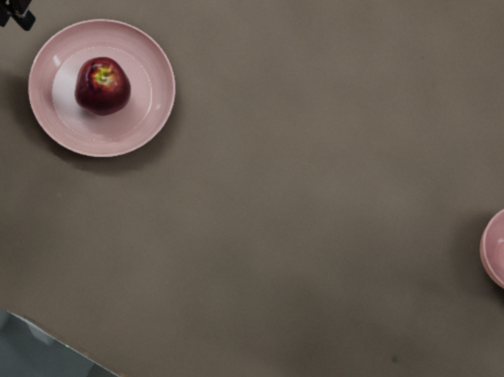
Query: Could you tell me the width of the dark red apple? [m] Tell me briefly.
Result: About 0.07 m, judging by the image.
Query: Guess how far the dark red apple is from the lens. [m] Answer in a sentence.
Result: The camera is 1.27 m from the dark red apple.
